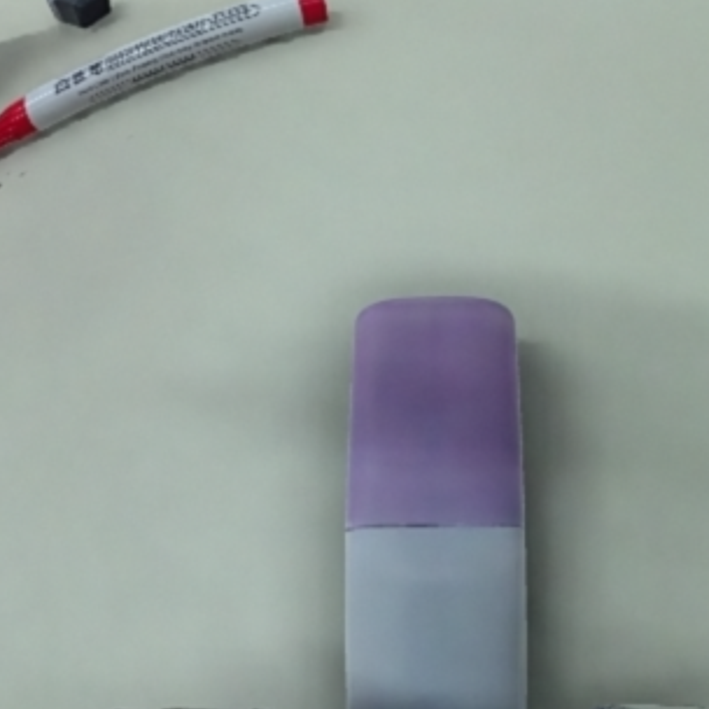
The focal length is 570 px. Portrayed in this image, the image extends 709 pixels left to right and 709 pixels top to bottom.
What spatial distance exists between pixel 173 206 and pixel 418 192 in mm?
59

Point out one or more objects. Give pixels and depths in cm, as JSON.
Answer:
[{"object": "whiteboard marker", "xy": [176, 38], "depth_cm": 15.1}, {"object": "small black block", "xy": [68, 8], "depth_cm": 18.5}]

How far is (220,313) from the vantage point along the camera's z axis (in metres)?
0.116

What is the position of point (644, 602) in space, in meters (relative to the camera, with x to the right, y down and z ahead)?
(0.048, 0.040, 0.078)

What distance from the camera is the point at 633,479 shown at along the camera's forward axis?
0.088 metres

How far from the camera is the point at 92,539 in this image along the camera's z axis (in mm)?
99

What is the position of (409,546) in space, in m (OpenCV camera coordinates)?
(0.007, 0.025, 0.071)

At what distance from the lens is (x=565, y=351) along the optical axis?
0.329 ft

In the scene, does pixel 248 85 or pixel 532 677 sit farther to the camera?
pixel 248 85

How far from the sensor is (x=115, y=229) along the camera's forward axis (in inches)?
5.24

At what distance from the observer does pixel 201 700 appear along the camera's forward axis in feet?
0.270

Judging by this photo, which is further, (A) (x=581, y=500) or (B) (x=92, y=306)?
(B) (x=92, y=306)

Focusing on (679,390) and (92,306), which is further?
(92,306)

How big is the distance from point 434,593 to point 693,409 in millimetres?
62

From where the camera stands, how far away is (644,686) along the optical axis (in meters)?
0.072

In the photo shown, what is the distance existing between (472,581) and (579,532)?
2.8cm

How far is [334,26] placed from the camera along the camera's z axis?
160mm
